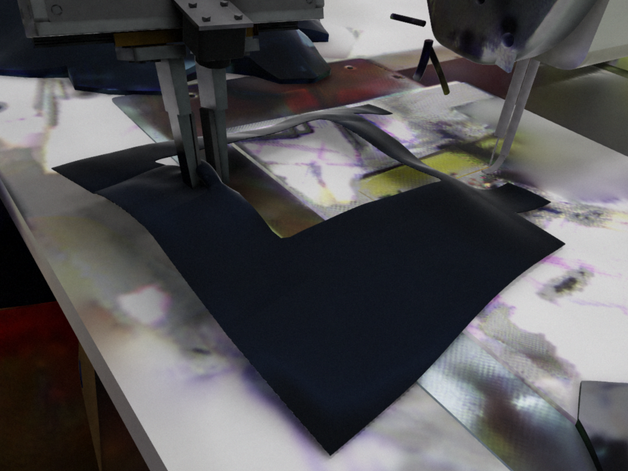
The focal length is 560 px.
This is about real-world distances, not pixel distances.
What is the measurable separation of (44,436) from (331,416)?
3.335 ft

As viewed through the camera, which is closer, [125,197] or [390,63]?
[125,197]

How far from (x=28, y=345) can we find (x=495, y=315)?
0.827 metres

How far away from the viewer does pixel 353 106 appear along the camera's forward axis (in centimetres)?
58.0

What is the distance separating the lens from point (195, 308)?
32.5 cm

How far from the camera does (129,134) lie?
48.9 cm

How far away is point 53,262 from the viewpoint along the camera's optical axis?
1.130 ft

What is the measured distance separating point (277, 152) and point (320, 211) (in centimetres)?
9.3

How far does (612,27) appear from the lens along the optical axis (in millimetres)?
346

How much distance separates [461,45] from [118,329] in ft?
0.928

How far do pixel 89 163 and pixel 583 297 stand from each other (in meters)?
0.338

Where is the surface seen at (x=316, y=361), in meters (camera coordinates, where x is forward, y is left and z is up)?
(0.277, -0.001, -0.062)

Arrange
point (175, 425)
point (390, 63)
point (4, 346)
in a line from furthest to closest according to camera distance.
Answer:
point (4, 346), point (390, 63), point (175, 425)

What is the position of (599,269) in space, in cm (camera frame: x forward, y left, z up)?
(38.8, -19.9, -2.4)

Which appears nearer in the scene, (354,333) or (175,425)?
(175,425)

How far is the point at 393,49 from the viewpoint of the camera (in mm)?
773

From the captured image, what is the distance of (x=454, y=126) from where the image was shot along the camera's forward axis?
56.4cm

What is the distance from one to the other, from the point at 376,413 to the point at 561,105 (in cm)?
52.4

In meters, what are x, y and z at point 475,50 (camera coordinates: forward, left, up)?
(0.369, -0.106, 0.122)

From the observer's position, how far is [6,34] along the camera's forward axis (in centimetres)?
61.0

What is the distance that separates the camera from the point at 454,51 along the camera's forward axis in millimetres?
388

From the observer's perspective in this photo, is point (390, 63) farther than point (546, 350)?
Yes

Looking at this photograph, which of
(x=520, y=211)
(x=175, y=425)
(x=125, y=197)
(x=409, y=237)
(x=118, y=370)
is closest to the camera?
(x=175, y=425)
